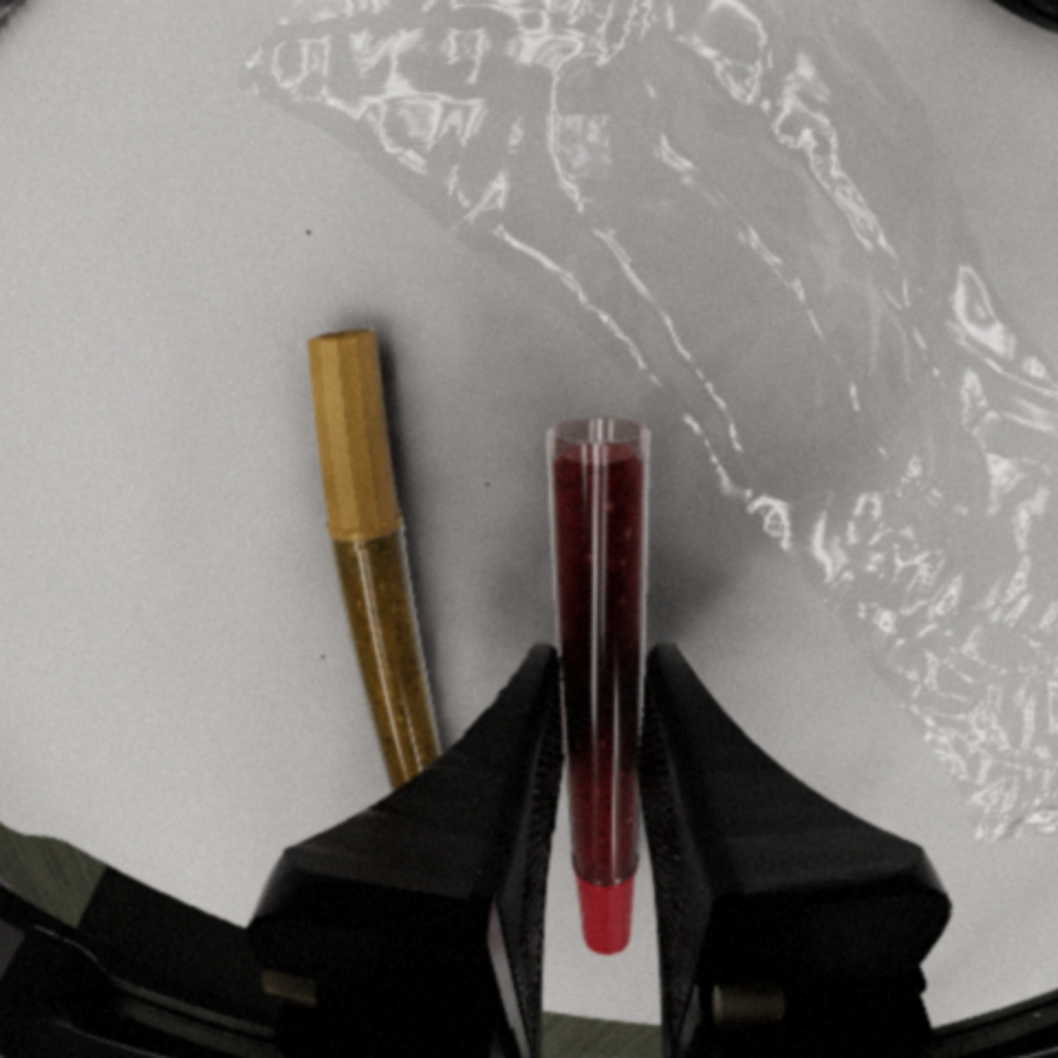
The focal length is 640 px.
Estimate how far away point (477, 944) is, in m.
0.042
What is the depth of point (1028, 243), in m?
0.100
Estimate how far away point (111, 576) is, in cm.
12.6
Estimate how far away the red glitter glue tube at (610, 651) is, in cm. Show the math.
Real size: about 1.4 cm
Edge pixels: (557, 651), (643, 651)
Size in the image = 643 - 557 = 86 px
Distance = focal length * real size / size in the image = 640 * 1.4 / 86 = 10.4 cm
